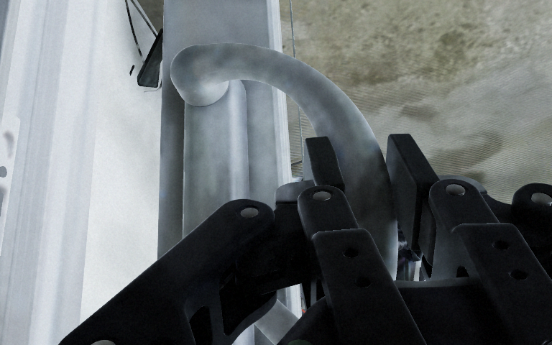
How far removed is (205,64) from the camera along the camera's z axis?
207 mm

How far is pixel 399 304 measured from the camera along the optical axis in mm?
84

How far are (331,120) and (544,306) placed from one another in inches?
3.99

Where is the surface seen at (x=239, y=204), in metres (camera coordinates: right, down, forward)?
(-0.009, 0.008, 0.123)

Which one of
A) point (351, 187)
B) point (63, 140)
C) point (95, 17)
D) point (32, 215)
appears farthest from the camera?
point (95, 17)

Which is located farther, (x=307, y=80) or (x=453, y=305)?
(x=307, y=80)

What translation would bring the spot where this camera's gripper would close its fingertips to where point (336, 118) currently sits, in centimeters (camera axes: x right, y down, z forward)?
(-0.6, -1.5, 0.1)

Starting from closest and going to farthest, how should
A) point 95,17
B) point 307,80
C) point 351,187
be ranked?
point 351,187, point 307,80, point 95,17

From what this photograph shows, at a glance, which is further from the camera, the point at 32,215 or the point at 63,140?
the point at 63,140

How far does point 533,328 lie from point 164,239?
0.16 meters

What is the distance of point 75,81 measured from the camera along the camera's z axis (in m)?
0.33

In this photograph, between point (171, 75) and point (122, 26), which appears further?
point (122, 26)

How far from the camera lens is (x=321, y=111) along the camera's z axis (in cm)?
17.6

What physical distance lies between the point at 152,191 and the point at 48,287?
4.434 ft

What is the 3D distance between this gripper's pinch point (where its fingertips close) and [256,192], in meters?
0.06

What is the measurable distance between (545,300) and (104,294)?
1256 millimetres

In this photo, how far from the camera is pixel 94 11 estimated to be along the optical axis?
36.3 centimetres

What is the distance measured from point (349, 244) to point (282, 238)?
2.4cm

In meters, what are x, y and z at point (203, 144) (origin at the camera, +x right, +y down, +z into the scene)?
(-0.031, -0.012, 0.215)

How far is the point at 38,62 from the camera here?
0.32 meters

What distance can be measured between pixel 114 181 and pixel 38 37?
106.6 centimetres

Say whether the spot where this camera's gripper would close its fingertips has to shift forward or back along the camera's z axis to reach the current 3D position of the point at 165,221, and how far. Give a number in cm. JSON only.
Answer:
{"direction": "forward", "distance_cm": 4.8}

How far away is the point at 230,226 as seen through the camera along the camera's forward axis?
0.378ft

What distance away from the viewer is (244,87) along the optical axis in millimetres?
236

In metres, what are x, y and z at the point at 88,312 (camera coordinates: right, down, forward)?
(-0.420, 0.314, 1.141)

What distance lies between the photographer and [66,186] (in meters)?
0.30

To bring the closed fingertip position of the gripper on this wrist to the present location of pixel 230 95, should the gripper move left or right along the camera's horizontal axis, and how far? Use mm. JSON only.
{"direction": "left", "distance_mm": 47}
